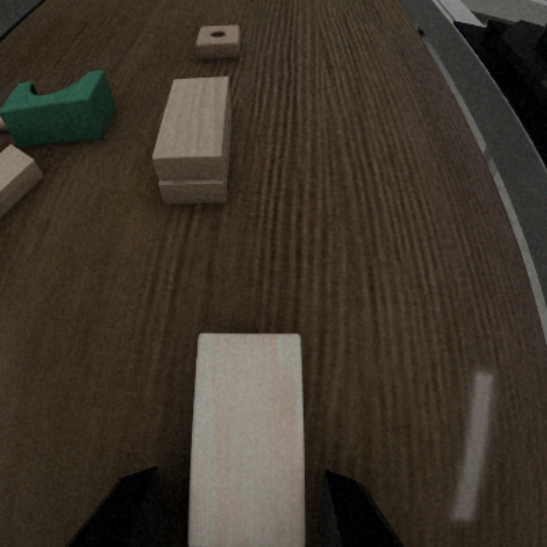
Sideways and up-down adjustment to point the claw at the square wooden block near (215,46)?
2.4 cm to the left and 16.5 cm up.
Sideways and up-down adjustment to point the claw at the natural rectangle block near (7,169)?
12.3 cm to the left and 8.8 cm up.
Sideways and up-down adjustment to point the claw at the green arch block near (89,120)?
8.4 cm to the left and 11.1 cm up.
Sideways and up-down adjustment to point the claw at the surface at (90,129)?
8.5 cm to the left and 10.6 cm up.
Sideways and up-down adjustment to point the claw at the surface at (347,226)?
4.2 cm to the right and 5.9 cm up.
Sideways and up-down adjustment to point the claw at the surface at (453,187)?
10.0 cm to the right and 7.7 cm up.
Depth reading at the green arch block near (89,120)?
18.3 cm.
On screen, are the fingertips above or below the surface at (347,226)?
Below.
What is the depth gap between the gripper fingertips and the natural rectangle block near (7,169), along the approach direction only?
9.8 cm.
